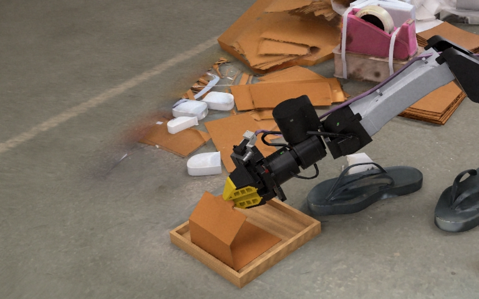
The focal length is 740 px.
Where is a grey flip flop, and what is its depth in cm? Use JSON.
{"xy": [365, 189], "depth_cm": 146.9}
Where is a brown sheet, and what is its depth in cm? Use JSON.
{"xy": [240, 240], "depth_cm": 139.2}
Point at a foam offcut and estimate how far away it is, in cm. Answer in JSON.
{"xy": [206, 159], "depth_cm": 163.4}
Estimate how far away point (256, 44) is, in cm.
209.5
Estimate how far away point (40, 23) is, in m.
2.538
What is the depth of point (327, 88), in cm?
189.3
